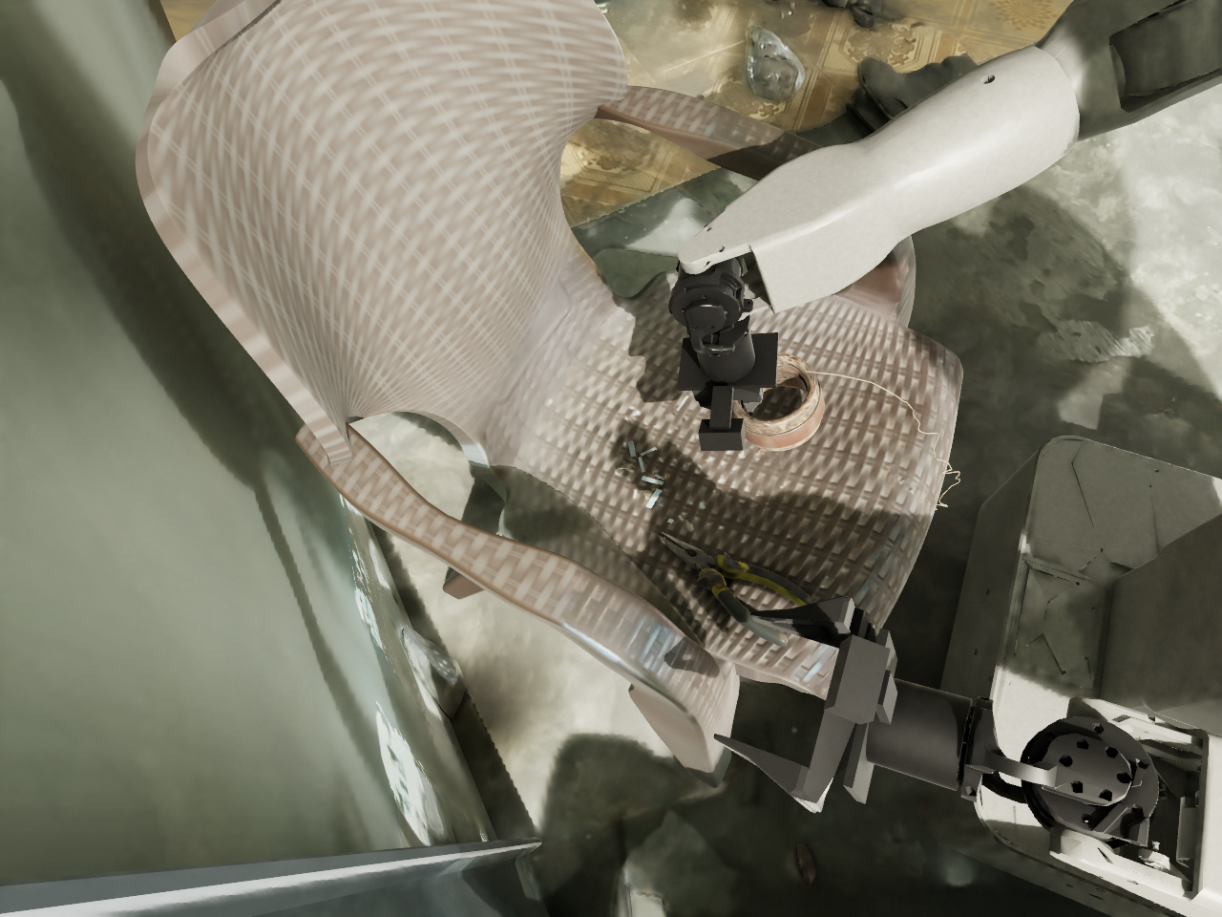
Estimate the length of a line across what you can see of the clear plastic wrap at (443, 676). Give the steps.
Physical size ≈ 12.9 cm
Opposite edges: (412, 628), (460, 703)
Apparent size = √((460 - 412)² + (703 - 628)²) = 89 px
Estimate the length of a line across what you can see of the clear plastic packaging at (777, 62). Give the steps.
Physical size ≈ 11.3 cm
Opposite edges: (747, 62), (799, 62)
Apparent size = 799 - 747 = 52 px
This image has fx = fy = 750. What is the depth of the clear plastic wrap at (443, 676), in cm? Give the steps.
Distance from the camera = focal length · physical size / apparent size = 750 · 12.9 / 89 = 108.7 cm
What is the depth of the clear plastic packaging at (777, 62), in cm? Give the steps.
Distance from the camera = focal length · physical size / apparent size = 750 · 11.3 / 52 = 163.0 cm
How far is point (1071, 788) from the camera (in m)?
0.41
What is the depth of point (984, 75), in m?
0.61
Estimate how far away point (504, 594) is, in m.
0.64
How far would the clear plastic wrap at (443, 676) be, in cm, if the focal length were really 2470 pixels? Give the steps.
Distance from the camera = focal length · physical size / apparent size = 2470 · 12.9 / 89 = 358.0 cm
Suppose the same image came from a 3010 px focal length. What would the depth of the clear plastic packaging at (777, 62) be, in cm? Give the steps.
Distance from the camera = focal length · physical size / apparent size = 3010 · 11.3 / 52 = 654.1 cm
